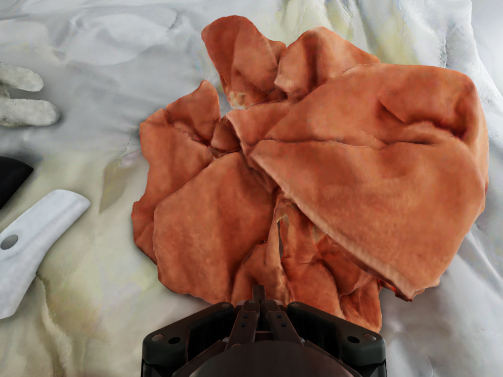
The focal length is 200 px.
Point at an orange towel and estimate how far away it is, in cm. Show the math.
Position in the image: (325, 116)
Edge pixels: (140, 142), (485, 202)
Size in the image = √((485 - 140)² + (202 - 142)²) = 350 px
Real size ≈ 40.3 cm
Distance = focal length × real size / size in the image = 200 × 40.3 / 350 = 23.0 cm
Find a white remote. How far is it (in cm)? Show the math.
Position in the image: (28, 231)
Edge pixels: (3, 230), (42, 258)
Size in the image = √((42 - 3)² + (258 - 230)²) = 48 px
Real size ≈ 4.8 cm
Distance = focal length × real size / size in the image = 200 × 4.8 / 48 = 20.0 cm
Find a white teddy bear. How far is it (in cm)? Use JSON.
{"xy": [40, 110], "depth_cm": 28.1}
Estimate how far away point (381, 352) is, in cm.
9.9
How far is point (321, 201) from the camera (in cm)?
19.7
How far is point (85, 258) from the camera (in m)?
0.22
